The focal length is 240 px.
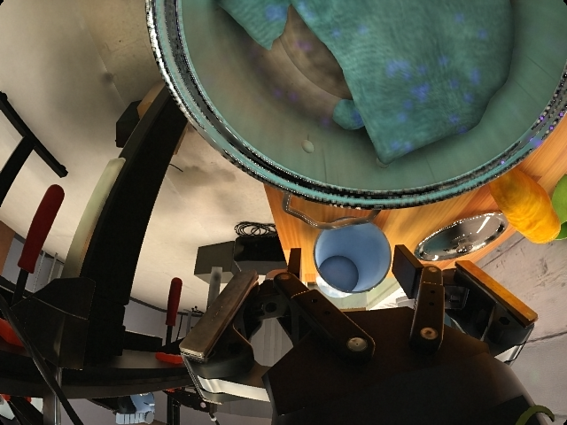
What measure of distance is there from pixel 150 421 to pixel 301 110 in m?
0.58

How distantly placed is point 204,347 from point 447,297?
12.0 centimetres

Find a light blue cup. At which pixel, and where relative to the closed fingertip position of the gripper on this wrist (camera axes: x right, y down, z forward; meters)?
(367, 251), offset (0.016, -0.002, 0.003)

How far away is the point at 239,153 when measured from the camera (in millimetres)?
57

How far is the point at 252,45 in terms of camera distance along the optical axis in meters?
0.06

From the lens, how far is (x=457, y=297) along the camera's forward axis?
0.10 metres

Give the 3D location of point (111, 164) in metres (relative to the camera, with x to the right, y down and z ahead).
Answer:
(-0.140, -0.039, 0.159)

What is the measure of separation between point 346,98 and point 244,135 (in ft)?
0.12

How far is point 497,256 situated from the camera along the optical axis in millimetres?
201

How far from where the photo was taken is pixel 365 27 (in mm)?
48

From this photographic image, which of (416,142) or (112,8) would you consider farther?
(112,8)

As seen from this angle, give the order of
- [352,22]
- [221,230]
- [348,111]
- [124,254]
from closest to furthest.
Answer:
[352,22] → [348,111] → [124,254] → [221,230]

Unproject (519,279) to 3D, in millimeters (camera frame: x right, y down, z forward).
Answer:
(247, 70, 160)

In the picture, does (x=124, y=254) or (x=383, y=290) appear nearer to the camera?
(x=124, y=254)

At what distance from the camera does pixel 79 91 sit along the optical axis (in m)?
0.57

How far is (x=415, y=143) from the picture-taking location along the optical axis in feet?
0.22

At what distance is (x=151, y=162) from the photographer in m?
0.34

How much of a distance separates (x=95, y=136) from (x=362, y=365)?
1.13 m
